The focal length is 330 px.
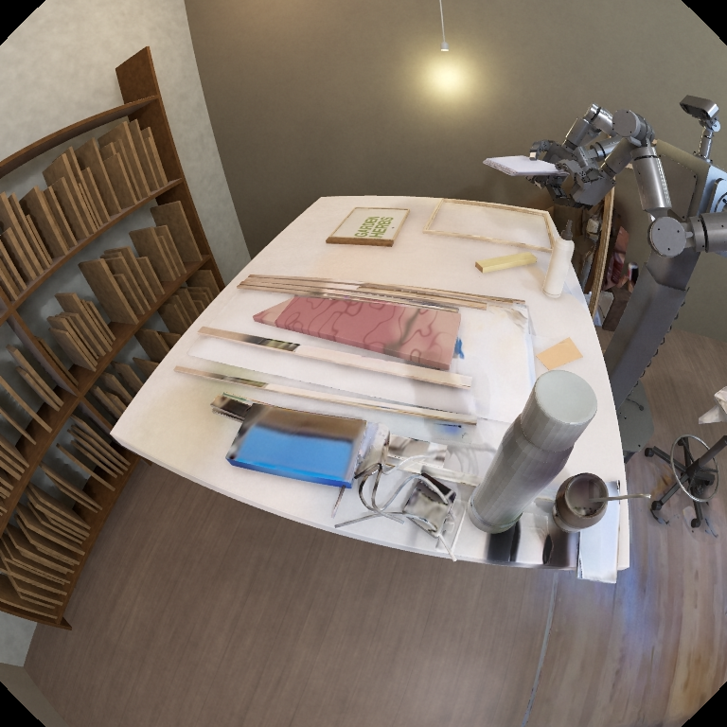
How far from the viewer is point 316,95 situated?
1.650m

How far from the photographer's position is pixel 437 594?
43.72 inches

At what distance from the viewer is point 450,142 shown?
1692 millimetres

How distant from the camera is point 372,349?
2.477ft

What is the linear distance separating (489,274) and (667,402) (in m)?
1.757

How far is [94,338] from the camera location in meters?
1.274

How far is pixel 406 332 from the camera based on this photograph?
0.761 m

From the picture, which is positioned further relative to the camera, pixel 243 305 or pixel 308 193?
pixel 308 193

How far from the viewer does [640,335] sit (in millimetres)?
852

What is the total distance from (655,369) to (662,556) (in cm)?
131.4

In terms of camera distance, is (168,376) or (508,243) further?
(508,243)

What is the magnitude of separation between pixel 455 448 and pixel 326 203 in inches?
56.86

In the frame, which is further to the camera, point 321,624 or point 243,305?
point 321,624

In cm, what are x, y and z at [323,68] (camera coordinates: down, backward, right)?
(-185.0, -149.9, -25.2)

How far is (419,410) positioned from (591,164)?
106.9 centimetres

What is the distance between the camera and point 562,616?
0.927 meters

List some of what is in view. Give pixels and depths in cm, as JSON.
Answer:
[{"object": "tall thermos", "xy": [489, 513], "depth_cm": 42.6}, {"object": "white glue bottle", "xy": [559, 246], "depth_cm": 75.5}, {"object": "blue brown box", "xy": [312, 437], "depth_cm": 60.7}, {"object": "long thin strip", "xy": [346, 360], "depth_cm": 73.8}, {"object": "thin cream strip", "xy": [441, 415], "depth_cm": 63.8}]

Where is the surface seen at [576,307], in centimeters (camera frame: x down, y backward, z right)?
(-16.6, -83.3, 63.0)
